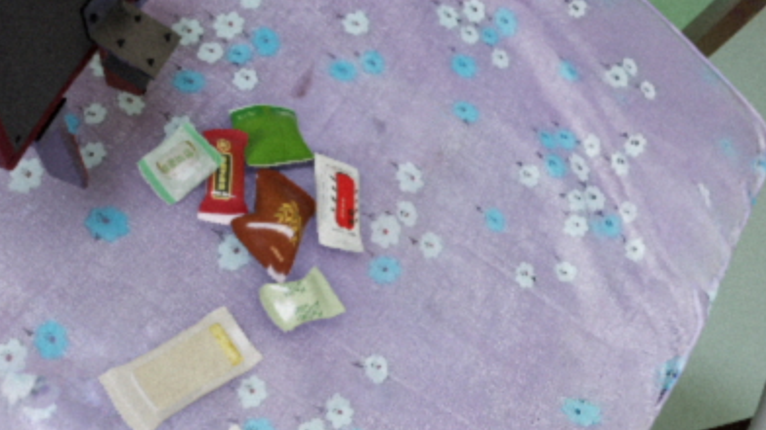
* **width of the beige packet at (180, 372) (centimetres):** 4
